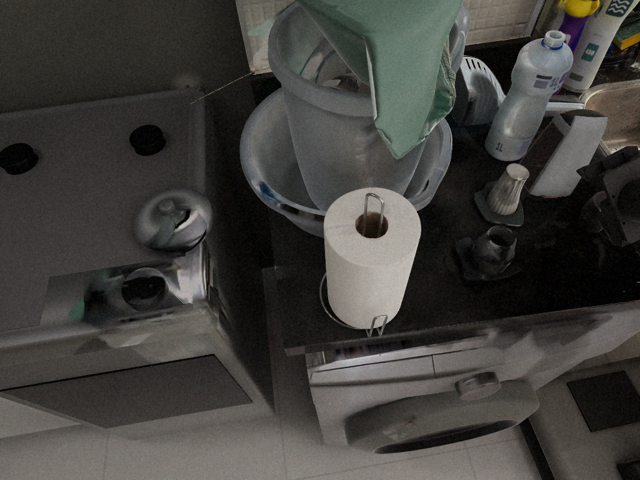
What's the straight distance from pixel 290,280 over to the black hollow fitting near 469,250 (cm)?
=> Around 32.1 centimeters, point to point.
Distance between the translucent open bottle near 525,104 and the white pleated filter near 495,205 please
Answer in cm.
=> I'd say 18.6 centimeters.
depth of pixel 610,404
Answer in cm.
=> It's 129.4 centimeters away.
